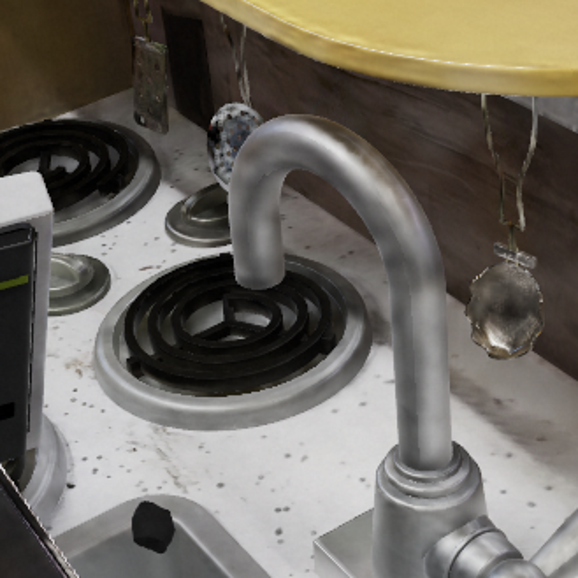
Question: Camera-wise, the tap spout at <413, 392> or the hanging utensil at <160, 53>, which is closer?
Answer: That's the tap spout.

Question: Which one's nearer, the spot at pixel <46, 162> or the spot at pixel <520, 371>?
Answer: the spot at pixel <520, 371>

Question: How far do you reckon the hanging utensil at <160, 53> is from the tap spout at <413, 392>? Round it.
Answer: Approximately 34 centimeters.

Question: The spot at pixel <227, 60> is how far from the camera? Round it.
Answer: 88 centimeters, roughly.

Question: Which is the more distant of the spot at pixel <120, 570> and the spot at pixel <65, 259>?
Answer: The spot at pixel <65, 259> is further away.

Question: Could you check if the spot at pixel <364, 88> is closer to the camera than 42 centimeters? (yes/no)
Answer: No.

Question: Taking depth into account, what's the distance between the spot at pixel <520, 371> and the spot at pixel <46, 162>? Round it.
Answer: ~33 centimeters

